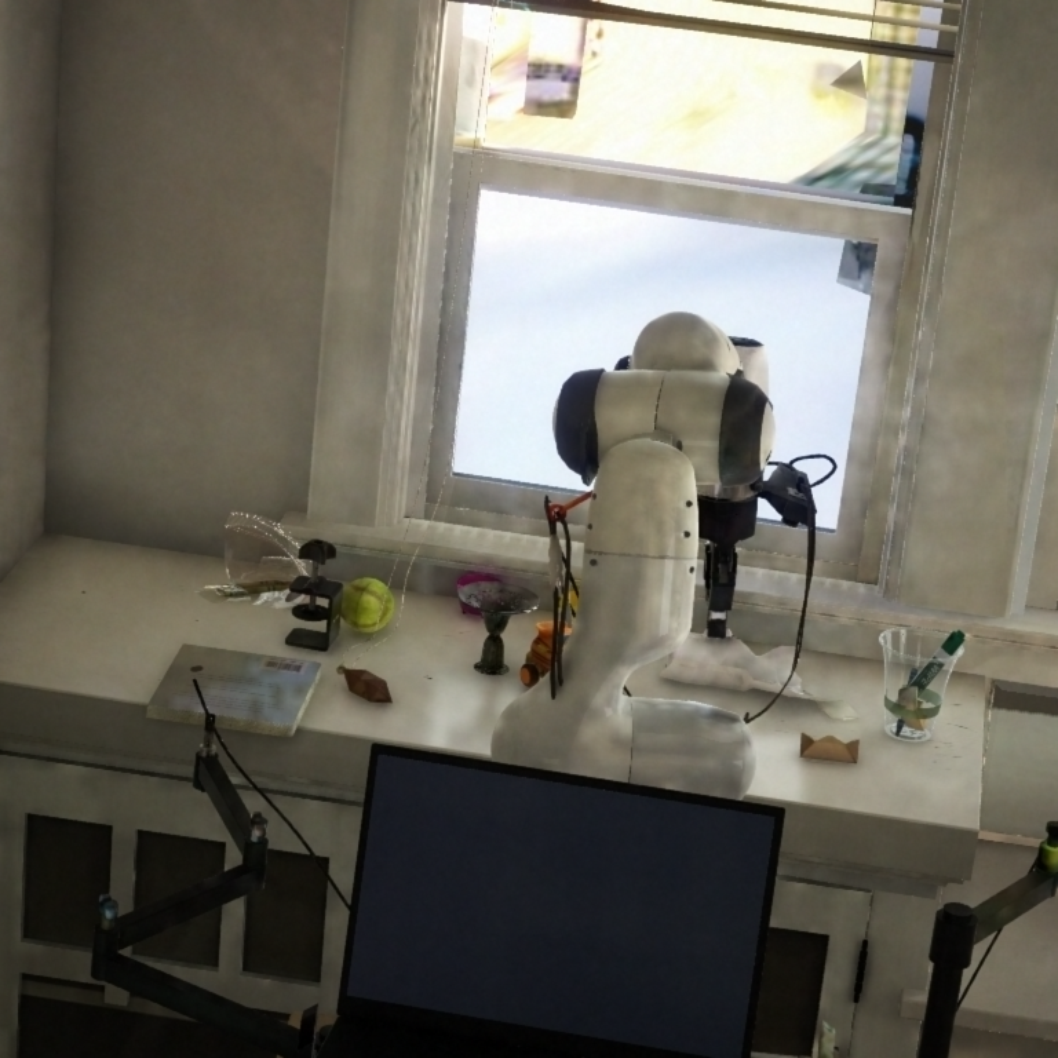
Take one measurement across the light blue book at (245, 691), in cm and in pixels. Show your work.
Physical size ≈ 16.3 cm
Endpoints: (162, 680), (309, 700)
Size in pixels = √((309 - 162)² + (700 - 680)²) = 148 px
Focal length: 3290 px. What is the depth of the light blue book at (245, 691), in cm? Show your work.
Distance = focal length × physical size / size in pixels = 3290 × 16.3 / 148 = 362.3 cm
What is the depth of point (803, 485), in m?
3.702
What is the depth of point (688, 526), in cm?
313.1
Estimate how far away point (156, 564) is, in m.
3.959
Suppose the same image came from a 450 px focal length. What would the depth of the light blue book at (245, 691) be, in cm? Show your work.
Distance = focal length × physical size / size in pixels = 450 × 16.3 / 148 = 49.6 cm
